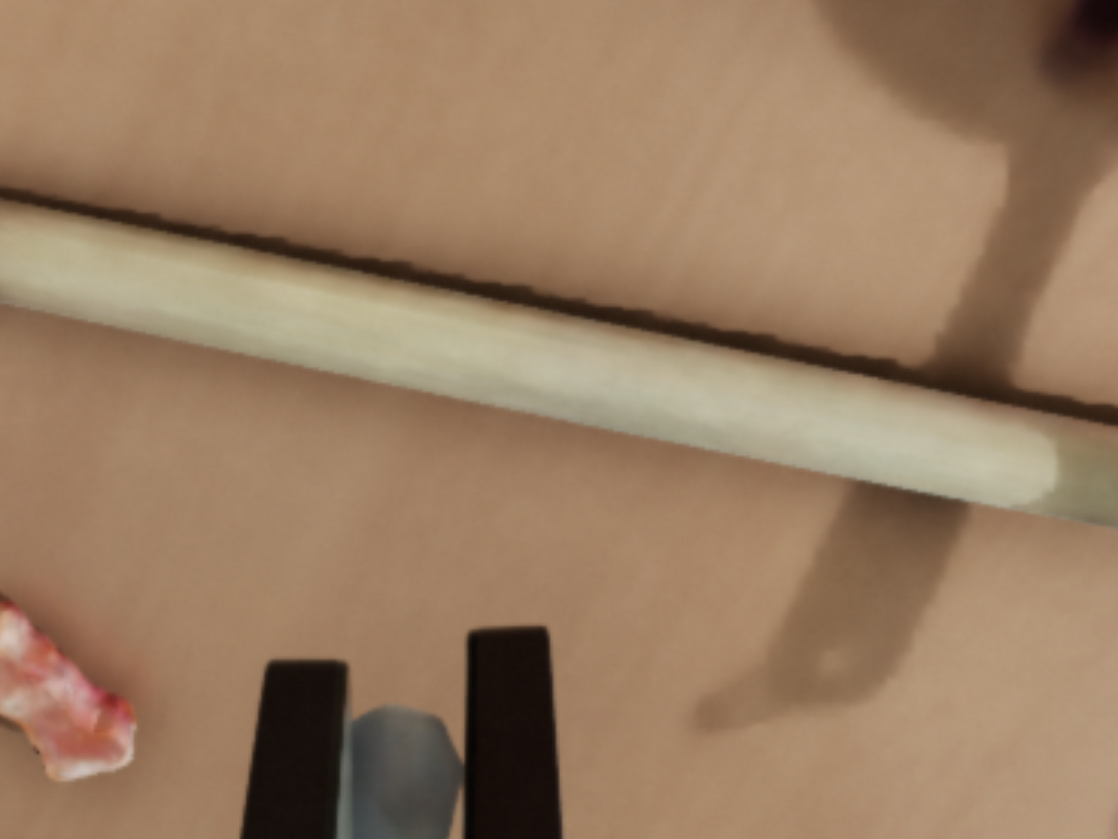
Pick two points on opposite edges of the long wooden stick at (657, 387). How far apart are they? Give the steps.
Actual size ≈ 1.2 cm
Opposite edges: (647, 437), (668, 335)
Size in pixels = √((668 - 647)² + (437 - 335)²) = 104 px
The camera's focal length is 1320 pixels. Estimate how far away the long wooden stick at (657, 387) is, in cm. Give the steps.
Distance from the camera = focal length × actual size / size in pixels = 1320 × 1.2 / 104 = 15.2 cm
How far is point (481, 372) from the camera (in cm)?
15.4
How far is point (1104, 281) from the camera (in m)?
0.162
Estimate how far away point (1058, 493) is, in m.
0.159
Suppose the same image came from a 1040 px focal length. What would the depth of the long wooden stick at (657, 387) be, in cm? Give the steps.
Distance from the camera = focal length × actual size / size in pixels = 1040 × 1.2 / 104 = 12.0 cm
